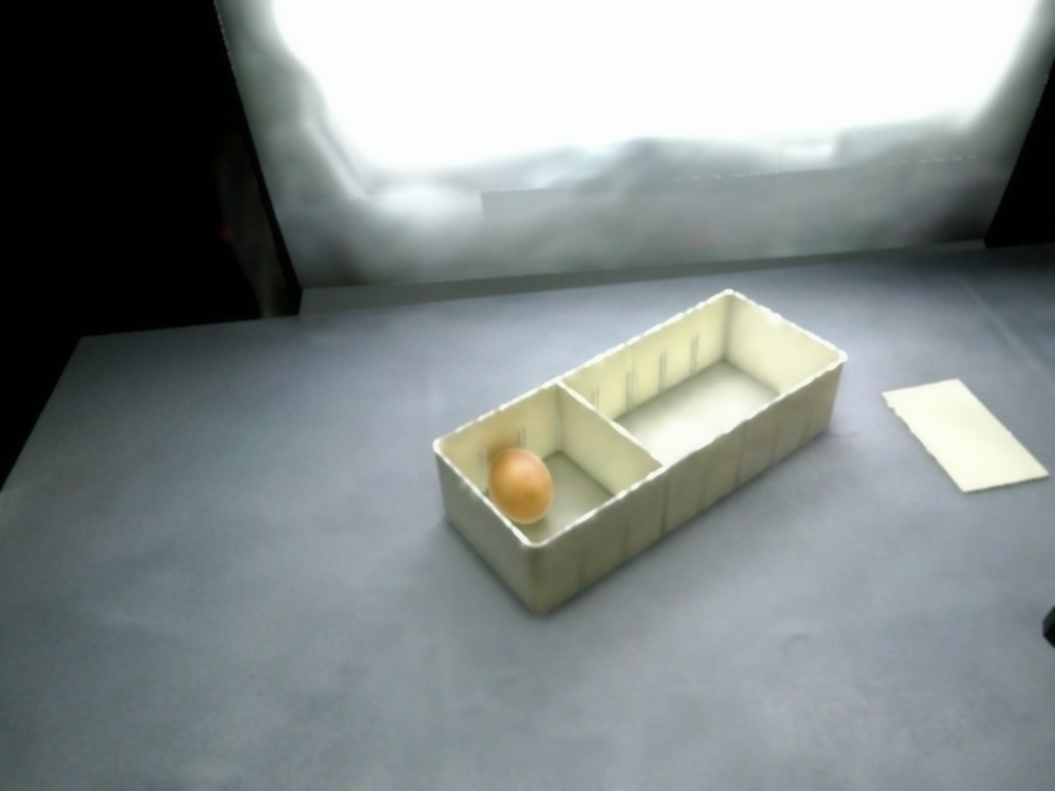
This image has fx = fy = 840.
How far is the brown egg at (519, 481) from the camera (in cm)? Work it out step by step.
Physical span ≈ 5.1 cm
Opposite edges: (519, 449), (519, 521)
Apparent span = 521 - 449 = 72 px
Depth = focal length * physical span / apparent span = 840 * 5.1 / 72 = 59.5 cm
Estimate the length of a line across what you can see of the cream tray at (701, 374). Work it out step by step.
Physical span ≈ 13.5 cm
Opposite edges: (595, 358), (697, 513)
Apparent span = sqrt((697 - 595)^2 + (513 - 358)^2) = 186 px
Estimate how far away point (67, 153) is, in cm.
92.3
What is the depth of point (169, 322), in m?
1.086
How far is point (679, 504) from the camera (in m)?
0.570
